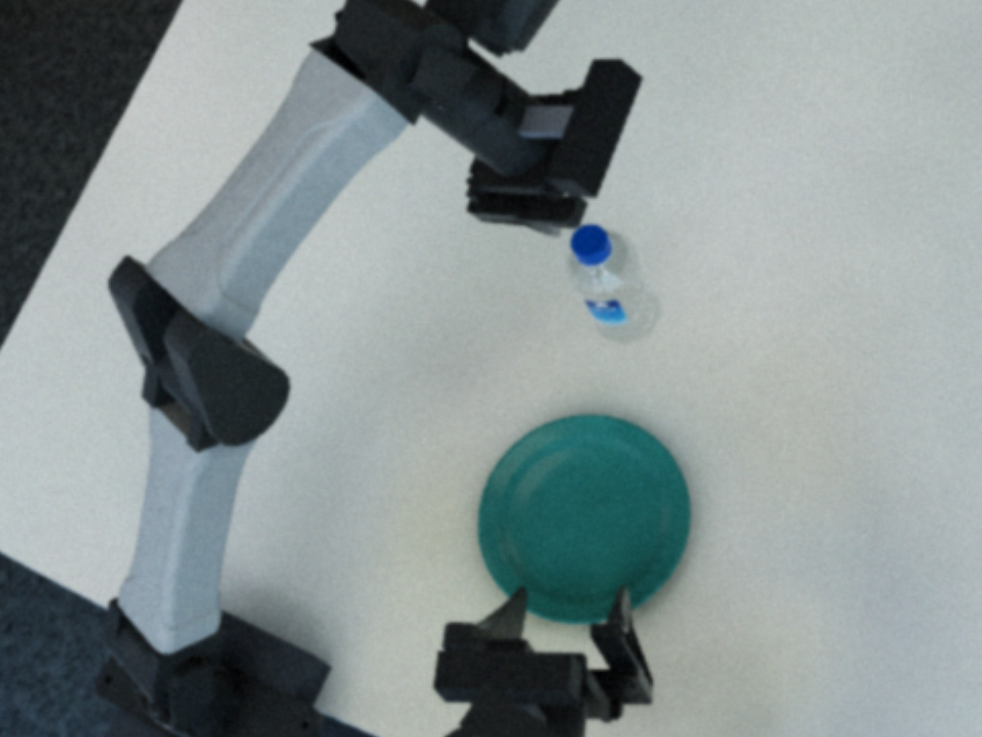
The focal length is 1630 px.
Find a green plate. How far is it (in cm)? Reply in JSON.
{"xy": [541, 510], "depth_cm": 131.7}
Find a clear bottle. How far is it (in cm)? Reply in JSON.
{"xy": [627, 281], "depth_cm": 128.7}
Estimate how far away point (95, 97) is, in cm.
279.5
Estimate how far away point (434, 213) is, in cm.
150.6
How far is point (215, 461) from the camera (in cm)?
109.8
